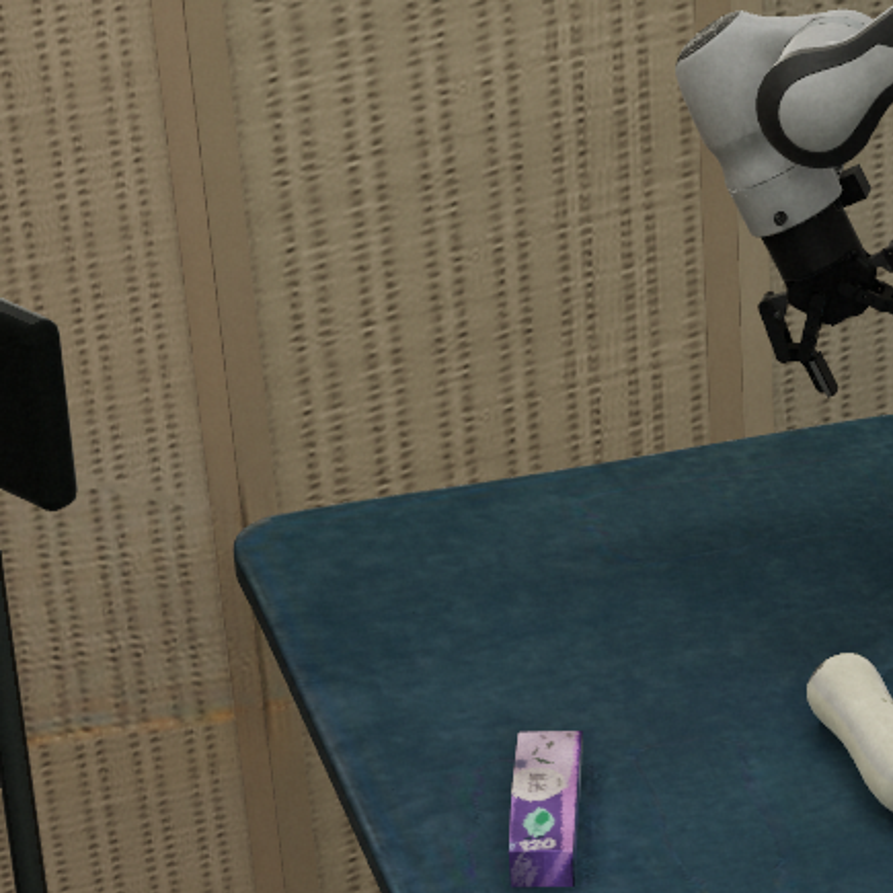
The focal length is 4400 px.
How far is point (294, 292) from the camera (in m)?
4.344
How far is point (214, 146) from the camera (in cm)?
422.8
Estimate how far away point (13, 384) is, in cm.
231.3
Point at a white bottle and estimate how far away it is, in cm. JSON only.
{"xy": [863, 694], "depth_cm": 369.4}
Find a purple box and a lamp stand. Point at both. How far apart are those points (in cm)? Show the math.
Purple box: at (538, 836), depth ≈ 356.7 cm
Lamp stand: at (35, 871), depth ≈ 252.7 cm
Gap in the image plane ≈ 23.0 cm
Depth gap = 356.7 − 252.7 = 104.0 cm
Total distance = √(gap in the image plane² + depth gap²) = √(23.0² + 104.0²) = 106.5 cm
